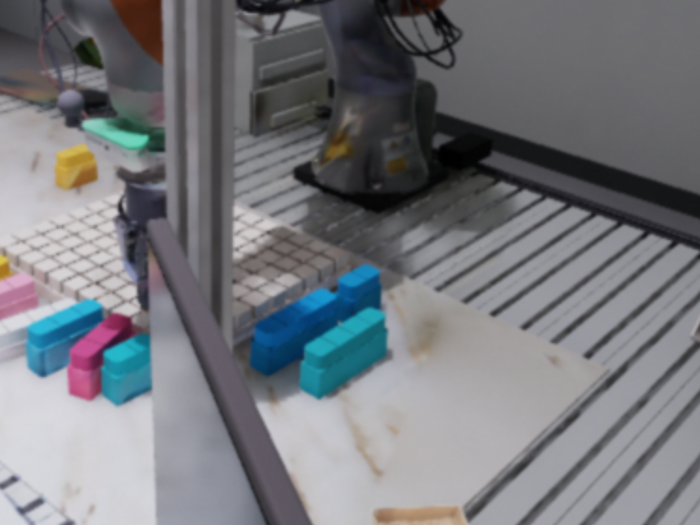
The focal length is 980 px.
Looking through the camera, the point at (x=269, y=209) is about 1.57 metres away.
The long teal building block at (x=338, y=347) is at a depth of 1.13 metres.
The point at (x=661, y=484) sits 1.06 metres from the camera.
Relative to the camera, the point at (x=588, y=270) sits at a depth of 1.45 metres.
